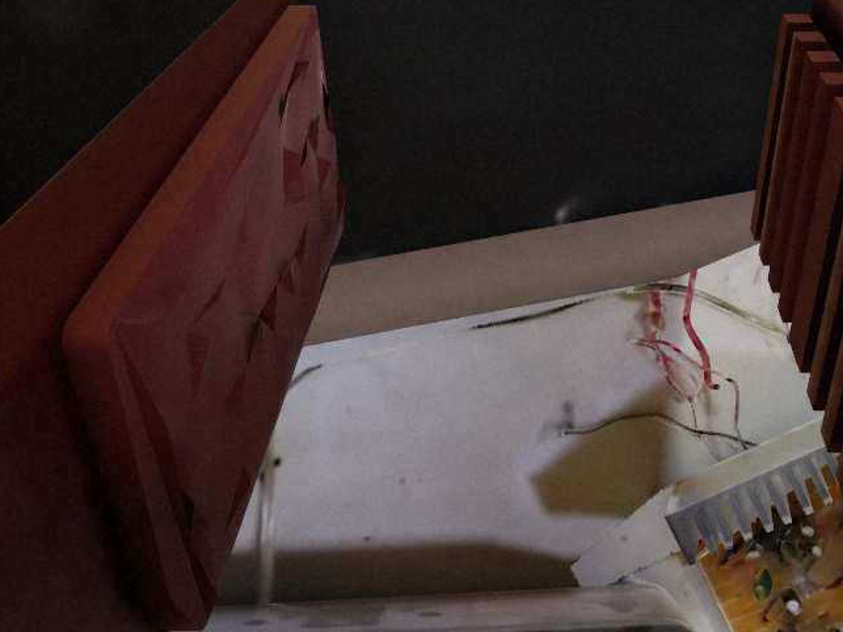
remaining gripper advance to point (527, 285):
5 inches
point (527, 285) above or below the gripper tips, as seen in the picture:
below
